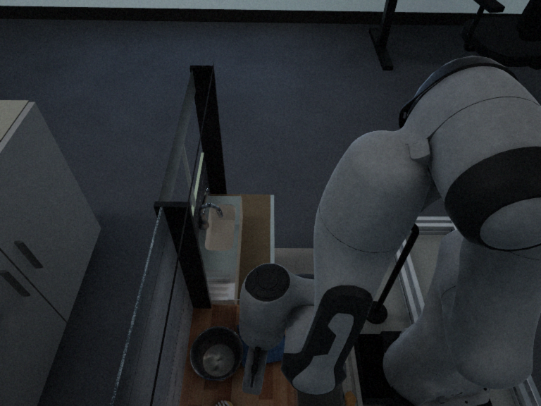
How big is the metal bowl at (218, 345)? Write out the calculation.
Physical size ≈ 11.5 cm
Edges: (197, 373), (236, 334)
Apparent size = √((236 − 197)² + (373 − 334)²) = 55 px
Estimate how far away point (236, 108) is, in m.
2.371
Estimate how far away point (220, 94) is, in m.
2.469
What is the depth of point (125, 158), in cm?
205.9
